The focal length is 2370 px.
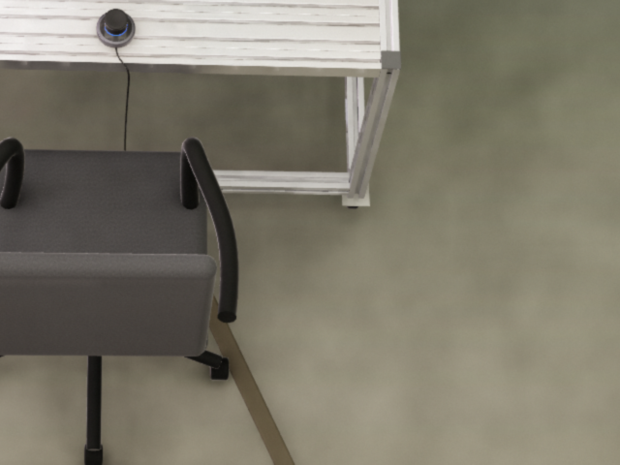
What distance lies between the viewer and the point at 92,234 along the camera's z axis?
191.67 inches

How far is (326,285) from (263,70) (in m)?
0.777

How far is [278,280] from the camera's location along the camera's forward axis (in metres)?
5.362

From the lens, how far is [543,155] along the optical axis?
554.3 centimetres

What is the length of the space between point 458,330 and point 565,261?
0.309m

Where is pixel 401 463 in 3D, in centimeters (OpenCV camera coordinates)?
(20.2, 51.0, 522.1)

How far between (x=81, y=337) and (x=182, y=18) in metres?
0.680

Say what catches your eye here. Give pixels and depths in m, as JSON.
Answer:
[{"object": "control knob", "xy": [108, 30], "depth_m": 4.690}, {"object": "chair", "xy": [129, 283], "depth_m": 4.333}]

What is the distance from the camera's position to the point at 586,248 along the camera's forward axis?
5462 mm

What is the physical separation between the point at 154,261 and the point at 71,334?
353mm

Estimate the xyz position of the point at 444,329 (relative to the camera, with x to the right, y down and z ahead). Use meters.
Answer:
(0.304, 0.220, 5.352)

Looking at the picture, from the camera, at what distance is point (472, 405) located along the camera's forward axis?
17.350ft

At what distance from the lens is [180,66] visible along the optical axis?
472.2 cm

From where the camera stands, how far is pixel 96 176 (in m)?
4.919

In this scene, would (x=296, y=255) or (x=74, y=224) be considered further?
(x=296, y=255)

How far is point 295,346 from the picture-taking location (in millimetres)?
5305

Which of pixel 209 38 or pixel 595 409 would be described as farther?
pixel 595 409

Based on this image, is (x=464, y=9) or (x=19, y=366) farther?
(x=464, y=9)
